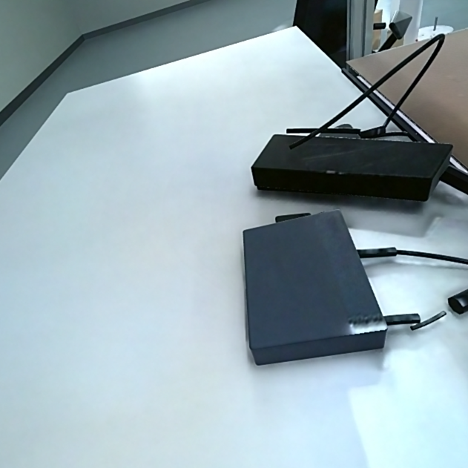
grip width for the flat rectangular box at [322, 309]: 0.11 m
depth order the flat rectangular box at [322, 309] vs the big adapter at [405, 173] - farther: the big adapter
